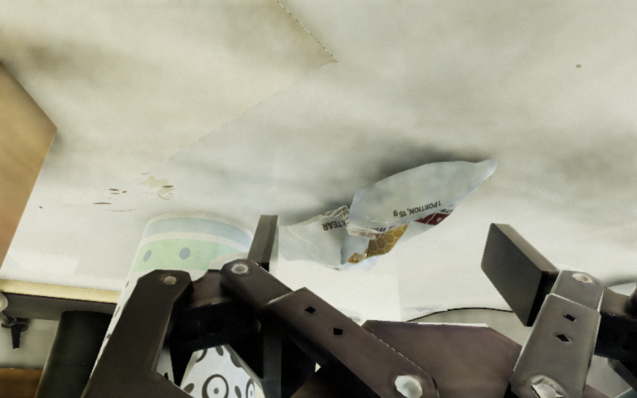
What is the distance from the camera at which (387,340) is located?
92 millimetres

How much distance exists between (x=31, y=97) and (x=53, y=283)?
0.26m

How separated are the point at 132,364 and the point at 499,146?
0.14 metres

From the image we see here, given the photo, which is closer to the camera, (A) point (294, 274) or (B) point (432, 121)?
(B) point (432, 121)

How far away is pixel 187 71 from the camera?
11.6 cm

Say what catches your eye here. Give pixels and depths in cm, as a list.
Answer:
- white sachet (391, 213): 14.3 cm

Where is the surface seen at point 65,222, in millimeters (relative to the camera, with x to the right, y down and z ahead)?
(-138, 13, 215)

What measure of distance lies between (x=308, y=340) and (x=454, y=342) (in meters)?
0.04

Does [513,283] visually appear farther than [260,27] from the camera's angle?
Yes

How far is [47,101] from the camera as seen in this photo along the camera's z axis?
127 millimetres

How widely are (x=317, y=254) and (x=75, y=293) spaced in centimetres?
24.7

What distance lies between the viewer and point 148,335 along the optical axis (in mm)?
85

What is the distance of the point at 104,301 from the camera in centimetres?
33.4

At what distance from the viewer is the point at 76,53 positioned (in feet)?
0.36

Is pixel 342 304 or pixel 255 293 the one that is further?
pixel 342 304

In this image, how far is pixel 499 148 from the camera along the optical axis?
0.15 meters

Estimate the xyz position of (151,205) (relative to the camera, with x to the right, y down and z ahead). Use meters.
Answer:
(-0.083, 0.003, 0.195)

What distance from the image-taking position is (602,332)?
0.12m
